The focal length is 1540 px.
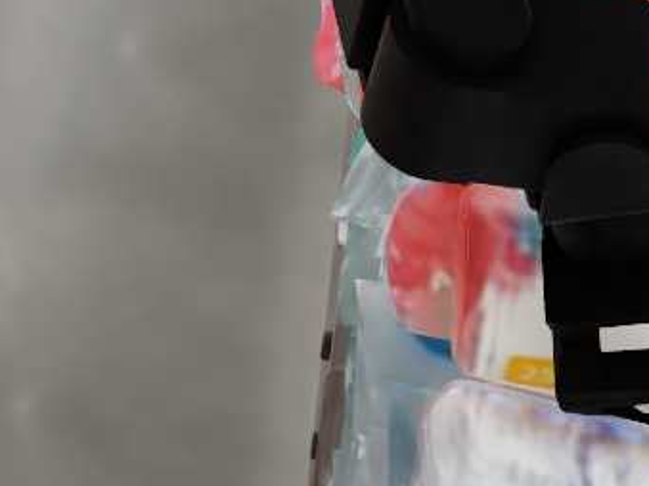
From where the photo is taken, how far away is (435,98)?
0.545 metres

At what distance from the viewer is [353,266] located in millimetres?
1122

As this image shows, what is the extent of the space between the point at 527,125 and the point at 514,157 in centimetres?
2.0

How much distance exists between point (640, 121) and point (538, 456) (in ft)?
0.535

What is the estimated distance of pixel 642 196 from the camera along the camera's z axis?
57.3cm

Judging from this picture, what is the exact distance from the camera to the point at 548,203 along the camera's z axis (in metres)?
0.580

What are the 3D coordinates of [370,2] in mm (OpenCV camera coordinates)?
(17, -90, 577)

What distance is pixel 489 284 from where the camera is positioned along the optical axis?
67.8 centimetres

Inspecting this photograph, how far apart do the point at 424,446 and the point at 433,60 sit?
8.33 inches

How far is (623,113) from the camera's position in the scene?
0.546 m

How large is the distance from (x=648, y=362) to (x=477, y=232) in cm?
10.1

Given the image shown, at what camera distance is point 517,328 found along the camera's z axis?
0.676 meters

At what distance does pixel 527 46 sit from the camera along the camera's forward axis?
55.2 centimetres

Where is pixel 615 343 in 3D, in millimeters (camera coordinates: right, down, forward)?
(129, 45, 686)

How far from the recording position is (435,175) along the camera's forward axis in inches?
22.88

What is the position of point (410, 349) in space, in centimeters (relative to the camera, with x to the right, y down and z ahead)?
(4.4, 5.4, 78.5)

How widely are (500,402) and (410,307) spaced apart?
0.102 m
